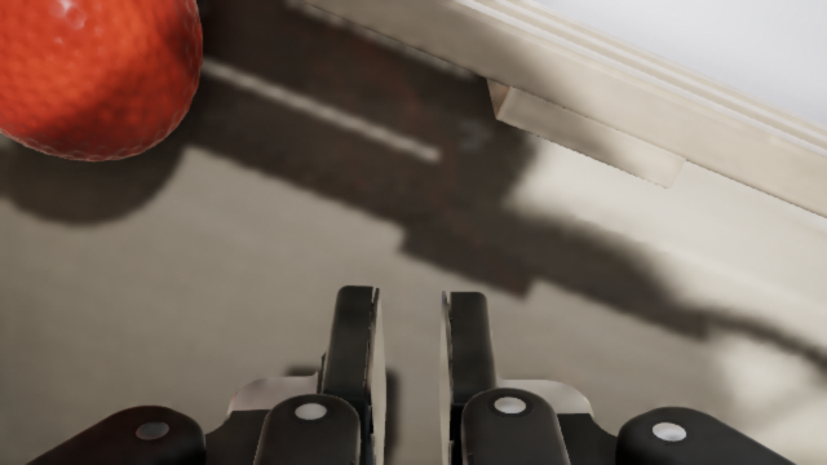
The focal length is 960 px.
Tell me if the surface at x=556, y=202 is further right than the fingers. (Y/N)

Y

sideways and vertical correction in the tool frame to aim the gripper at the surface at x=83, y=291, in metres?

To line the gripper up with the surface at x=83, y=291 in its own frame, it should move 0.073 metres left and 0.012 metres down.

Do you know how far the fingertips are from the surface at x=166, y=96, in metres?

I estimate 0.061 metres.

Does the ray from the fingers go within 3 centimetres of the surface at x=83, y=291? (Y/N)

N

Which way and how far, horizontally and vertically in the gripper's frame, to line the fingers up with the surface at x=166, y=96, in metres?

To line the gripper up with the surface at x=166, y=96 in its own frame, it should move 0.044 metres left and 0.039 metres up.

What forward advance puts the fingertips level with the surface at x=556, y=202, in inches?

Something like 1.7 inches.

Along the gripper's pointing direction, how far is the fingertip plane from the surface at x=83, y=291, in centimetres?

4.6 centimetres along the approach axis.

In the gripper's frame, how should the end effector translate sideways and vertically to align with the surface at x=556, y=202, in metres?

It's 0.031 metres right and 0.010 metres up in the gripper's frame.

